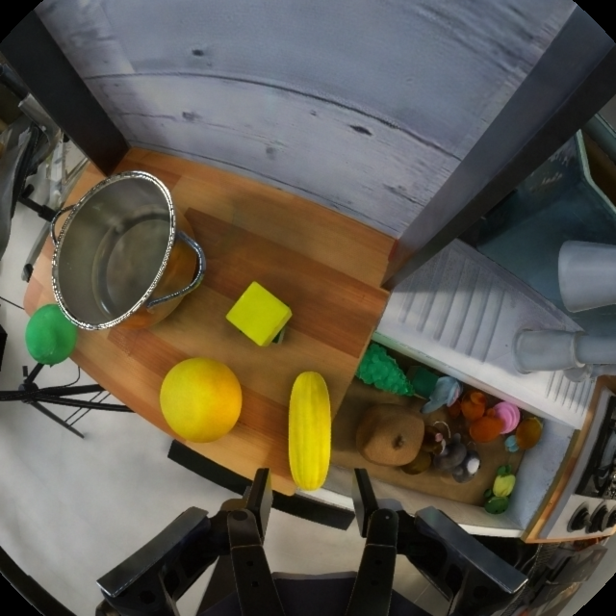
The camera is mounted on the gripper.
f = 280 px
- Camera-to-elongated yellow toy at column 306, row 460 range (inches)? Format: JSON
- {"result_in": 7.2}
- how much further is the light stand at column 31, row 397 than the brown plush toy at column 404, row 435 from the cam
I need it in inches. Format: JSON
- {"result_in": 5.1}
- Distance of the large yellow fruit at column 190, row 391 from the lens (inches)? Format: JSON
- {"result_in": 6.5}
